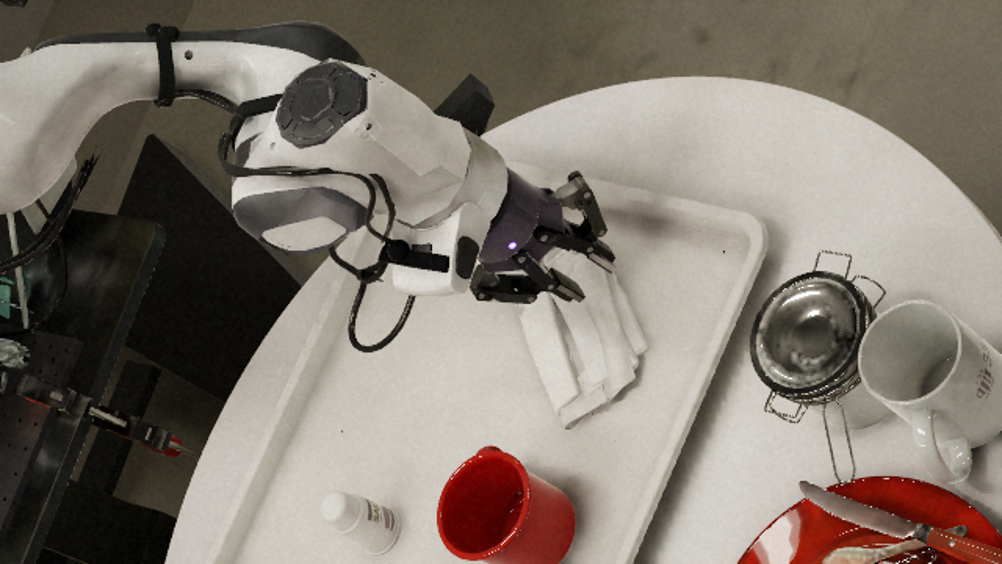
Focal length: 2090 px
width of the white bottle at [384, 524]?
about 0.04 meters

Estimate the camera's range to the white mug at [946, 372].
about 1.56 meters

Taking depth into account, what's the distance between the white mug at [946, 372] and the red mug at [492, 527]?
about 0.41 meters

